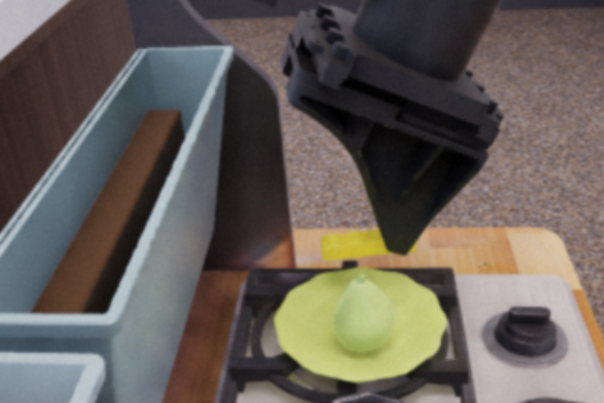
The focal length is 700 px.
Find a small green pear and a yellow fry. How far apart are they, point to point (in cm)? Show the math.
Small green pear: at (362, 325), depth ≈ 36.0 cm
Yellow fry: at (333, 245), depth ≈ 38.7 cm
Difference in the image plane ≈ 4.5 cm
Depth difference = 38.7 − 36.0 = 2.7 cm
Straight-line distance = √(difference in the image plane² + depth difference²) = √(4.5² + 2.7²) = 5.2 cm
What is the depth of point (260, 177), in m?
0.46
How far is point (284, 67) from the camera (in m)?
0.34
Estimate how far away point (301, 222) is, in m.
1.55
